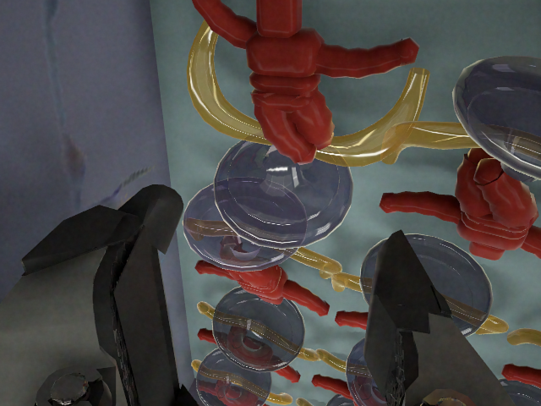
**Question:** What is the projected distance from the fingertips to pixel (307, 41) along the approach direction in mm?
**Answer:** 13 millimeters.

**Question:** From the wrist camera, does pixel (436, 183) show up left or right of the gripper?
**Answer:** Right.

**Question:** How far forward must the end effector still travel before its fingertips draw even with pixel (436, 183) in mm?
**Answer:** 28 millimeters.

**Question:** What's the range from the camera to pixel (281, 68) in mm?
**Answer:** 117 millimeters.

